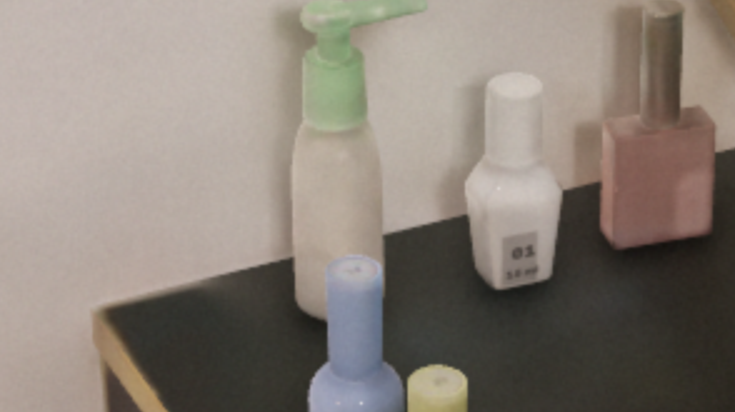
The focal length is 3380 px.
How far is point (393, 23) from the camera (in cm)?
117.6
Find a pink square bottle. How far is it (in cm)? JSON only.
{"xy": [651, 191], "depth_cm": 118.1}
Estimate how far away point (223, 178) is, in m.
1.177
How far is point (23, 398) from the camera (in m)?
1.187
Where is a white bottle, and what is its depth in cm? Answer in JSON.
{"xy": [506, 243], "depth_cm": 115.9}
